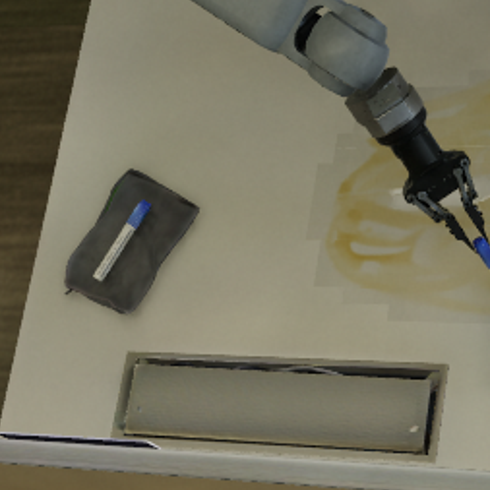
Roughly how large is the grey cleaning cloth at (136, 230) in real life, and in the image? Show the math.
Real span ≈ 20.6 cm
Edge pixels: (93, 301), (164, 186)
Span in the image = sqrt((164 - 93)^2 + (301 - 186)^2) = 135 px
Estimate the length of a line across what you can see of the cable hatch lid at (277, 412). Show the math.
Real span ≈ 10.3 cm
Edge pixels: (275, 443), (280, 372)
Span in the image = sqrt((280 - 275)^2 + (443 - 372)^2) = 71 px
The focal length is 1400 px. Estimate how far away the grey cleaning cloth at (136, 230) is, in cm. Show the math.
Distance = focal length * real span / span in the image = 1400 * 20.6 / 135 = 213.6 cm
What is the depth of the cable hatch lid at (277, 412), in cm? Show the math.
Distance = focal length * real span / span in the image = 1400 * 10.3 / 71 = 203.1 cm
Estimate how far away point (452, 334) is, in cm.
192.4
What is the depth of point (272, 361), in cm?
199.9
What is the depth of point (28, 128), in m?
3.258
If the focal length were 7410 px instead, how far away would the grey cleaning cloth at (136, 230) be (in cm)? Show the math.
Distance = focal length * real span / span in the image = 7410 * 20.6 / 135 = 1130.7 cm
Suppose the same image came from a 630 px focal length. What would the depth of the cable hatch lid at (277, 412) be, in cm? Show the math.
Distance = focal length * real span / span in the image = 630 * 10.3 / 71 = 91.4 cm
